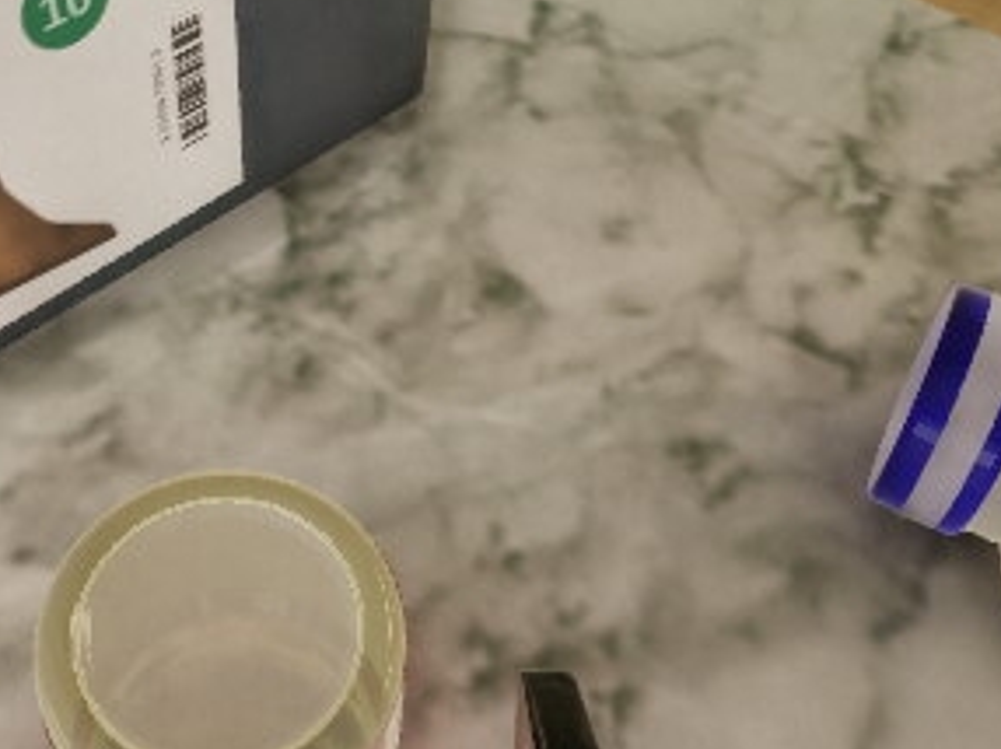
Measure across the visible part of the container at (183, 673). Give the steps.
Actual size ≈ 4.1 cm
Edge pixels: (38, 693), (401, 693)
Size in the image = 401 - 38 = 363 px
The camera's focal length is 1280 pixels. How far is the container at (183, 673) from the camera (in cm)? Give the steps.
Distance = focal length · actual size / size in the image = 1280 · 4.1 / 363 = 14.5 cm
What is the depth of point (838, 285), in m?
0.254
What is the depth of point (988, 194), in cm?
27.1
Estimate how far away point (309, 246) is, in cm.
26.1
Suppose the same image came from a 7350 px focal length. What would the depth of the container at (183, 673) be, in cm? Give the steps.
Distance = focal length · actual size / size in the image = 7350 · 4.1 / 363 = 83.0 cm
